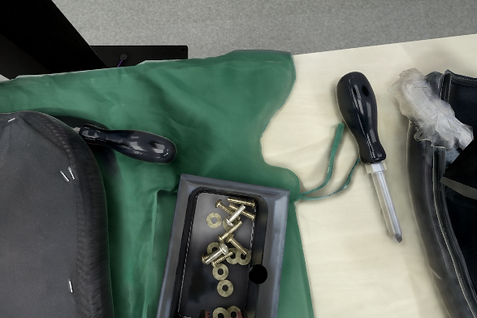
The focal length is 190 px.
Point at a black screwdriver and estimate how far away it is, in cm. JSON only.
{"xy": [123, 142], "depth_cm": 20.0}
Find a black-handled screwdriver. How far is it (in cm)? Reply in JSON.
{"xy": [364, 122], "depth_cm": 21.0}
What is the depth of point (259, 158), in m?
0.226
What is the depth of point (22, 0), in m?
0.315
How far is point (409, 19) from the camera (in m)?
1.126
